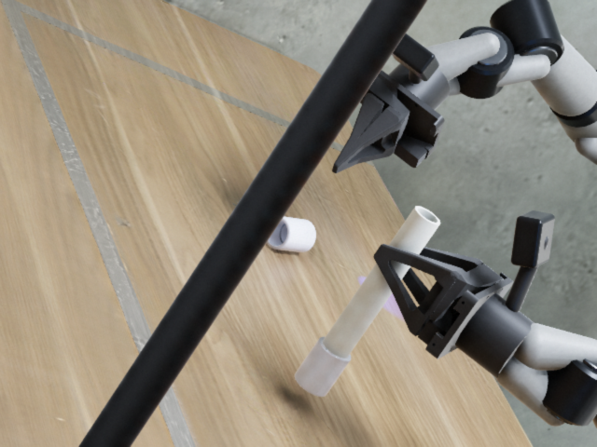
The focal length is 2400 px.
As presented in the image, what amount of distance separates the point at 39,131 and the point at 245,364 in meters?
0.34

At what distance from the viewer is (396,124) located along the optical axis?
2303 millimetres

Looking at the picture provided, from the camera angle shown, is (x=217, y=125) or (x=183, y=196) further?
(x=217, y=125)

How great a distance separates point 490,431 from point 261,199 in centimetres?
128.7

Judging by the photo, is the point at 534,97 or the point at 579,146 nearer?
the point at 579,146

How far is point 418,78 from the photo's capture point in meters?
2.32

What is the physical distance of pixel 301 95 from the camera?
283.6 cm

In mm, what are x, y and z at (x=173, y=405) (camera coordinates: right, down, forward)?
(-103, 149, 1961)

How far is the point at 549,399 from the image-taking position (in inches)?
79.40

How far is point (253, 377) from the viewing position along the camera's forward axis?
209.4 centimetres

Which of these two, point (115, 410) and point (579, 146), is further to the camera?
point (579, 146)

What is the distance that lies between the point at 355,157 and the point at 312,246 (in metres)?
0.15

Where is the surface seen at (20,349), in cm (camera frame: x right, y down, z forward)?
(-21.9, 10.0, 189.4)

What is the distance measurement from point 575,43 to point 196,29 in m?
0.52

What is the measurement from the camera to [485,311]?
2004 millimetres

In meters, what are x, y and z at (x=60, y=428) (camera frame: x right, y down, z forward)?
(-0.181, 0.156, 1.822)

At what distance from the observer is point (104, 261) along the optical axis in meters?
2.12

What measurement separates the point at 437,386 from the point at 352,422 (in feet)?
0.66

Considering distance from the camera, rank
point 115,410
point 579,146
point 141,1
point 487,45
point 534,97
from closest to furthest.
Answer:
point 115,410 → point 487,45 → point 579,146 → point 141,1 → point 534,97

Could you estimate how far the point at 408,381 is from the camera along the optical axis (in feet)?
7.49

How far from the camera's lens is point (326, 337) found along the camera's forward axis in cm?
207.7

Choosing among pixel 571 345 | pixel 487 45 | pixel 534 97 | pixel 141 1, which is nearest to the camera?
pixel 571 345

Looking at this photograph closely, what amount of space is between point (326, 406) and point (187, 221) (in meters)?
0.28
